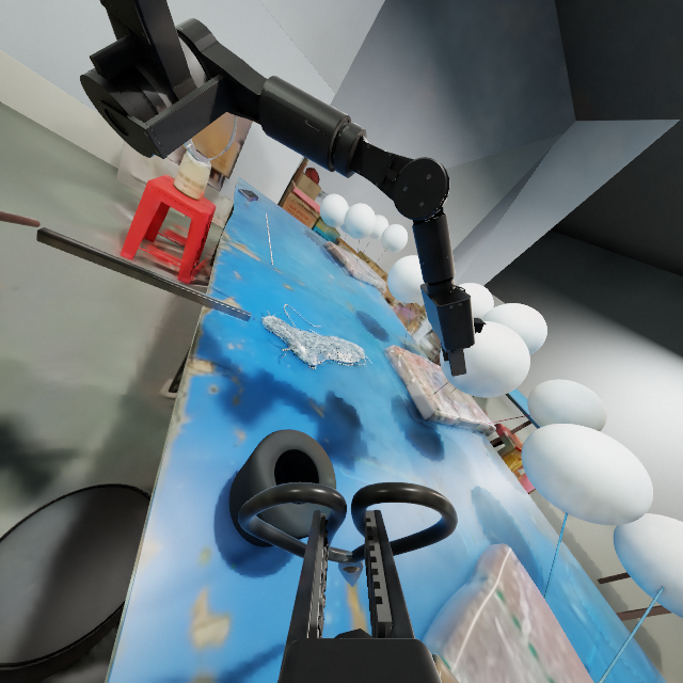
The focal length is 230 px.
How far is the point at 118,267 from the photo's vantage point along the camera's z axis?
1.303 feet

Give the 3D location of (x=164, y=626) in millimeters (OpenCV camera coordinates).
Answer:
(-146, 236, 189)

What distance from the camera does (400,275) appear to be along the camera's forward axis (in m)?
0.898

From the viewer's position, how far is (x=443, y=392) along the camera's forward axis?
0.937m

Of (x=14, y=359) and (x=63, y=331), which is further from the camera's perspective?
(x=63, y=331)

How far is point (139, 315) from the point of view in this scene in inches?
46.16

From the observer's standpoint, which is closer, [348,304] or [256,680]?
[256,680]

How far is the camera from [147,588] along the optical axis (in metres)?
0.196

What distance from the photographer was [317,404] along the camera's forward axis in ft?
1.631

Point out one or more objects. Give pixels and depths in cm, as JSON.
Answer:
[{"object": "mottled block", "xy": [459, 412], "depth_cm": 88.6}, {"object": "white ball", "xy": [584, 483], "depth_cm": 43.9}, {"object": "red plastic stool", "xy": [158, 189], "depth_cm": 123.8}, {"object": "black scissors", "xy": [258, 527], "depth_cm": 10.8}]

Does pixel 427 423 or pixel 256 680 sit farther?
pixel 427 423

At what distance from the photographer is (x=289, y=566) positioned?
27.0 cm

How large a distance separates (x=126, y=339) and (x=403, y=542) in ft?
4.512

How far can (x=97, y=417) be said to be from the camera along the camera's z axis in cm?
79.3

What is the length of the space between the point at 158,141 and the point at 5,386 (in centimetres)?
101.9

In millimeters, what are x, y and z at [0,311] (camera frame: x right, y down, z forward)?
(-1246, -111, 834)

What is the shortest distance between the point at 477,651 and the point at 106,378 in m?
1.269

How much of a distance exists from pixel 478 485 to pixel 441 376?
47.2 centimetres
